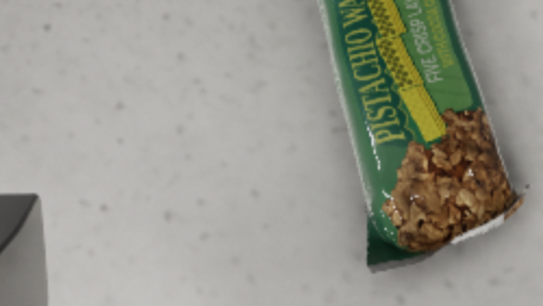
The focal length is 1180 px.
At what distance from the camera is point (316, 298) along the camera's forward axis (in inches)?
14.20

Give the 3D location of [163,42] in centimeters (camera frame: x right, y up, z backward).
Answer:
(-3.5, 3.6, -38.2)

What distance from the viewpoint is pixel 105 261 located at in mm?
365

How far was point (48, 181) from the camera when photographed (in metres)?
0.371

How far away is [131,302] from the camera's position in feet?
1.185

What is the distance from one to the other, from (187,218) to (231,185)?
0.017m

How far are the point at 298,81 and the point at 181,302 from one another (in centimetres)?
7.9

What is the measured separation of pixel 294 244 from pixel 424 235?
0.135 ft

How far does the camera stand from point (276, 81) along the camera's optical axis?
14.88 inches

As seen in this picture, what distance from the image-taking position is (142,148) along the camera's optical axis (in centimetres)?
37.3

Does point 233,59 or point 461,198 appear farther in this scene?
point 233,59

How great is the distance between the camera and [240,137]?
1.225 feet

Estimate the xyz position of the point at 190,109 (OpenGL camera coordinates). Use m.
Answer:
(-0.026, 0.014, -0.376)

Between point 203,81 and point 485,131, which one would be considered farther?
point 203,81

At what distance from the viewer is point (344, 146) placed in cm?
37.2

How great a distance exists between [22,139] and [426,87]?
0.419 ft
